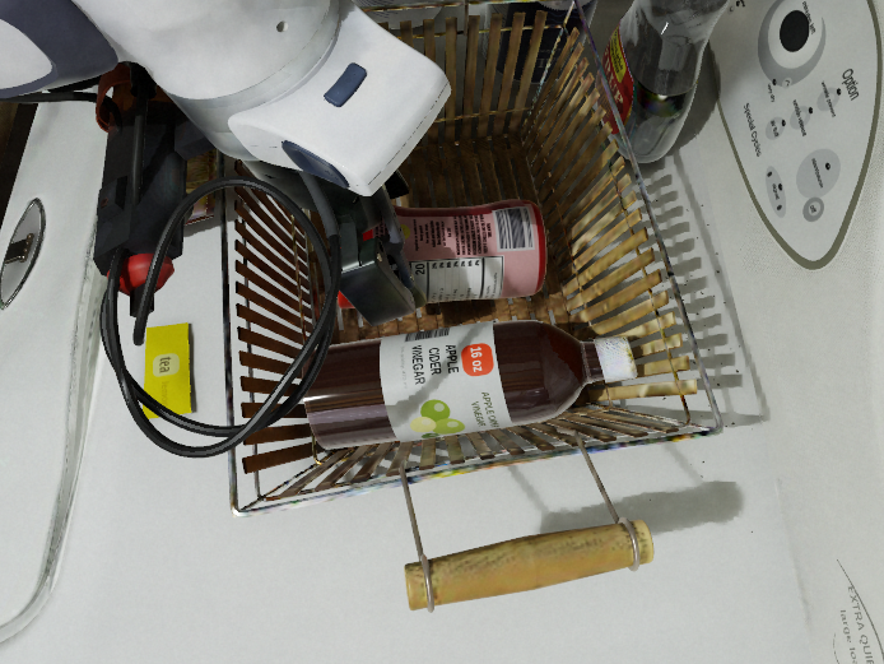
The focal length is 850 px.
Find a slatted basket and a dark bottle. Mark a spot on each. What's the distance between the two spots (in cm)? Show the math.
Slatted basket: at (480, 565), depth ≈ 35.8 cm
Dark bottle: at (366, 407), depth ≈ 48.0 cm
Gap across the image ≈ 7.5 cm
Depth gap = 48.0 - 35.8 = 12.2 cm
Straight-line distance = √(gap across the image² + depth gap²) = √(7.5² + 12.2²) = 14.3 cm
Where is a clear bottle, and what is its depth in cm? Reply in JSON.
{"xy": [654, 107], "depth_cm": 60.4}
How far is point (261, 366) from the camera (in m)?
0.472
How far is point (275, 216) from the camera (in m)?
0.560
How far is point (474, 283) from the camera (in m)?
0.536
